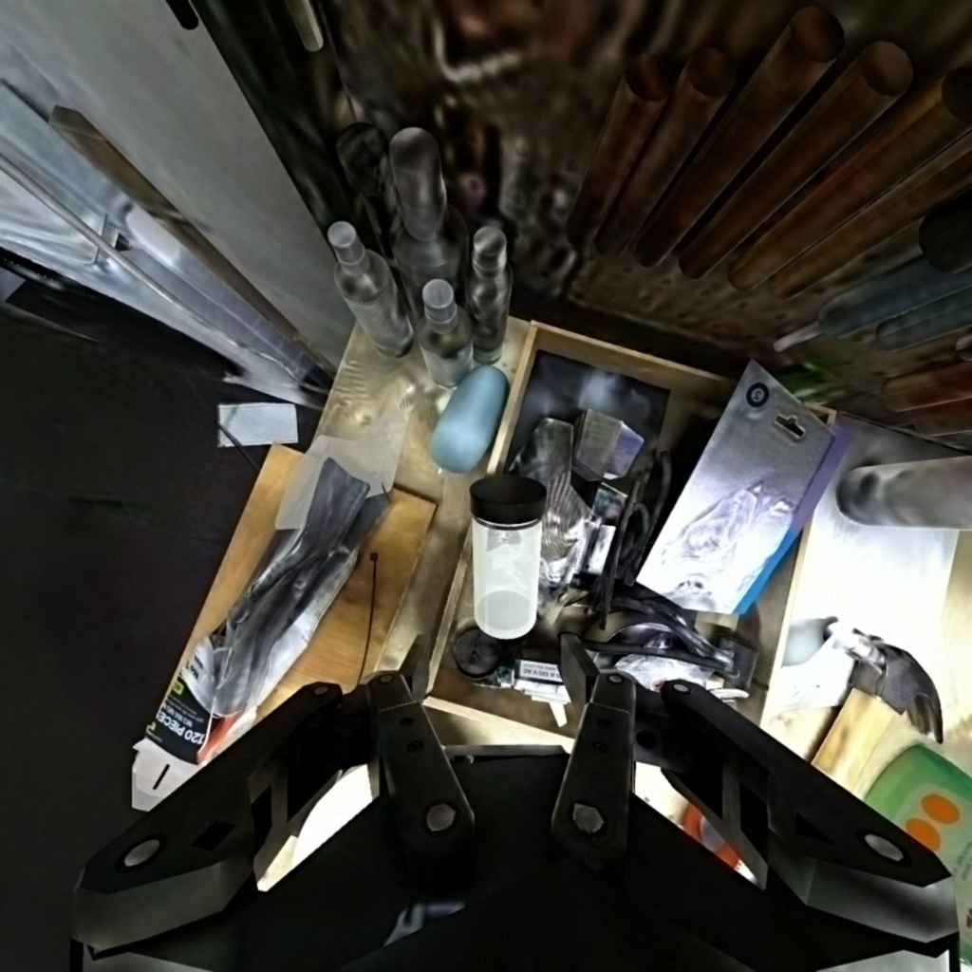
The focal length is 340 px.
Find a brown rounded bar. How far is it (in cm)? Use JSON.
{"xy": [700, 97], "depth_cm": 11.4}
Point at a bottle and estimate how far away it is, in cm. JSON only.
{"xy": [487, 333], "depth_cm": 23.9}
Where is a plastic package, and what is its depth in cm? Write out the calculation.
Location: (266, 645)
Edge pixels: (240, 592), (312, 634)
Span in the image = sqrt((312 - 240)^2 + (634 - 592)^2) = 83 px
Physical span: about 6.0 cm
Distance = focal length * physical span / span in the image = 340 * 6.0 / 83 = 24.6 cm
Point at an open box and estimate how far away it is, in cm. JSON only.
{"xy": [694, 389], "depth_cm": 27.8}
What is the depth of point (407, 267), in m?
0.20
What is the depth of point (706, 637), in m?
0.28
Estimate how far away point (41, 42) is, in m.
0.21
